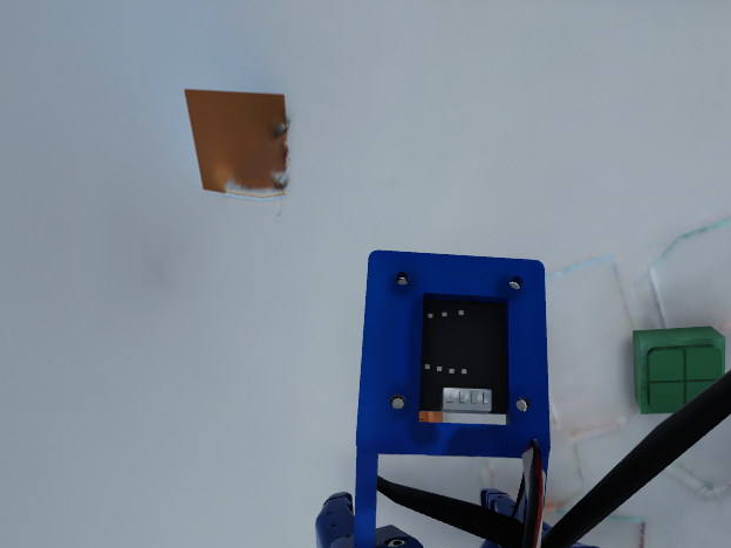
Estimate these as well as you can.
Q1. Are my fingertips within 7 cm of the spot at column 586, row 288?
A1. no

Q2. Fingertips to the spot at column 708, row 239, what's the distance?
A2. 14.9 cm

